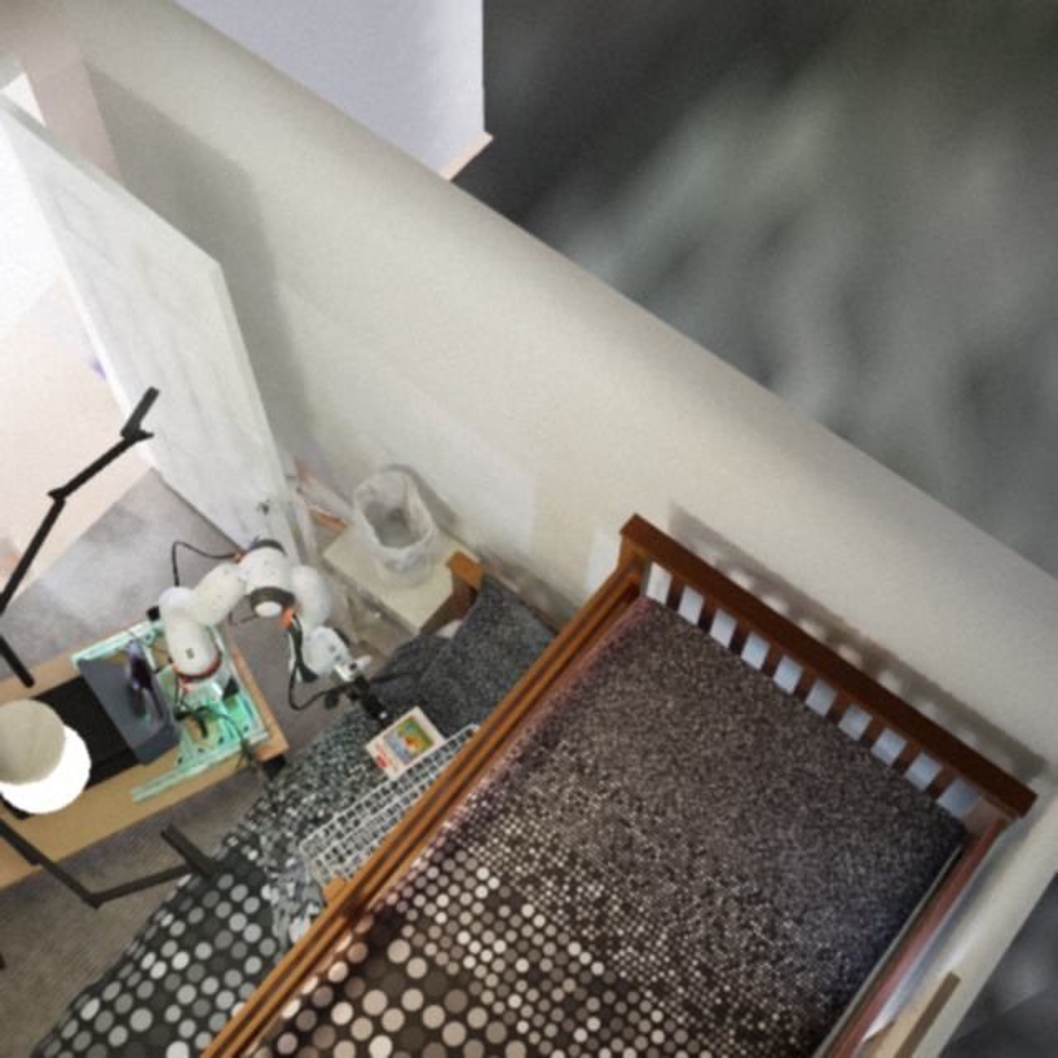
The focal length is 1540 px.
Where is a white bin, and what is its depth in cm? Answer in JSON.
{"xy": [407, 518], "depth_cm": 473.4}
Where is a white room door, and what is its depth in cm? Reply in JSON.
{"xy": [228, 462], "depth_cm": 477.6}
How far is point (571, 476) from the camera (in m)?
3.917
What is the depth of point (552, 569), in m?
4.473
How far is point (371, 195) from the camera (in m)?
3.505
